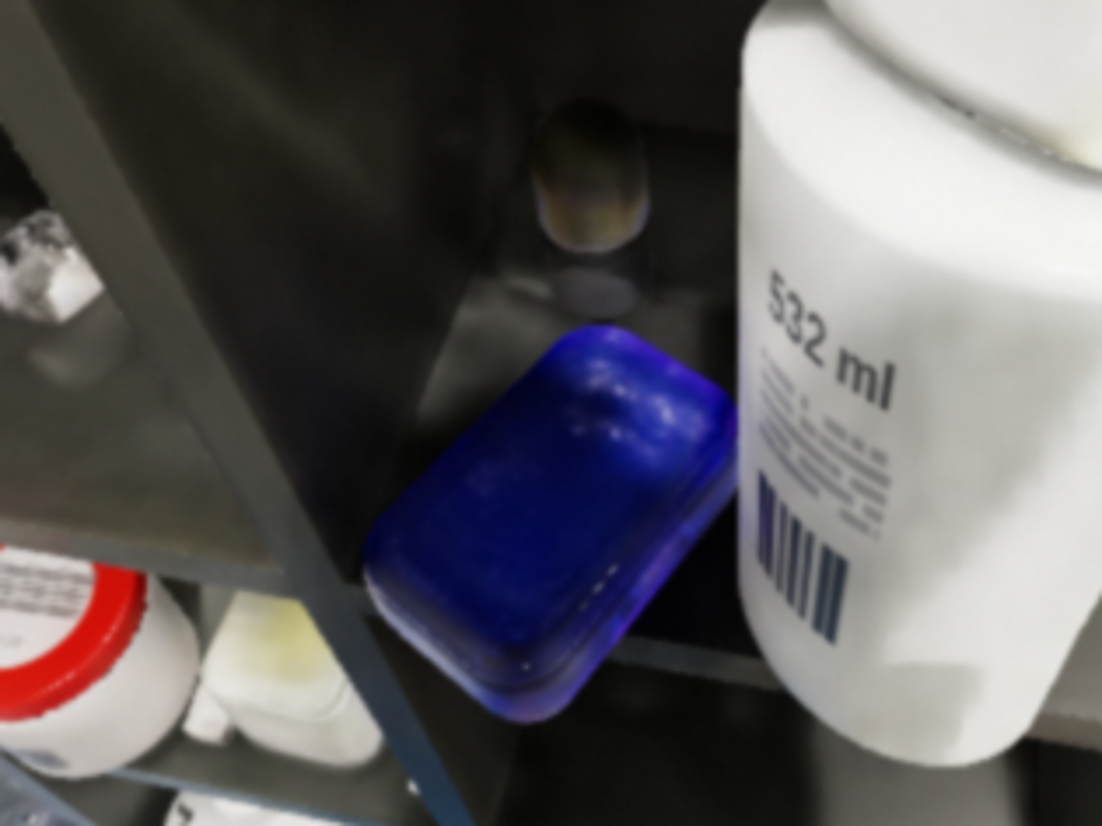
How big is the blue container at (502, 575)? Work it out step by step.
Real span ≈ 10.2 cm
Edge pixels: (429, 657), (680, 364)
Span in the image = √((680 - 429)² + (657 - 364)²) = 386 px
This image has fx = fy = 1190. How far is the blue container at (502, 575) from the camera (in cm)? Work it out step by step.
Depth = focal length · real span / span in the image = 1190 · 10.2 / 386 = 31.4 cm
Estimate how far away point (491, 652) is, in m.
0.28
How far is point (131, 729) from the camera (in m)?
0.53
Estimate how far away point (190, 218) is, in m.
0.23
